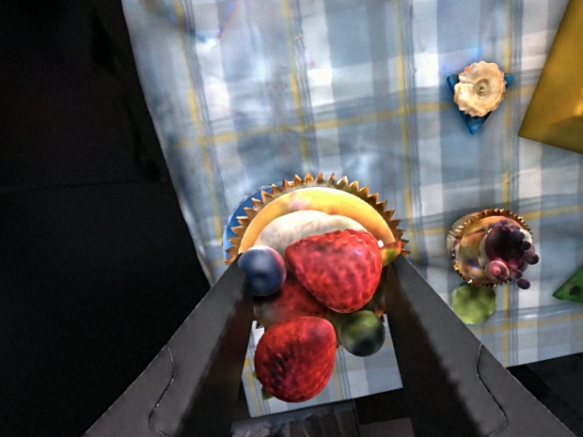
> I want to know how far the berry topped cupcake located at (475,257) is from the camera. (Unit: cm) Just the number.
24.6
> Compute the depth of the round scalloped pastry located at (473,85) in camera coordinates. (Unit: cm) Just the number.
24.2
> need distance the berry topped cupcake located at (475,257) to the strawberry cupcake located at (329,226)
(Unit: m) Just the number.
0.207
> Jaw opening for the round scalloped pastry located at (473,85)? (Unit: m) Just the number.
0.041
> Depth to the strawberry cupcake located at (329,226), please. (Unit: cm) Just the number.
8.6
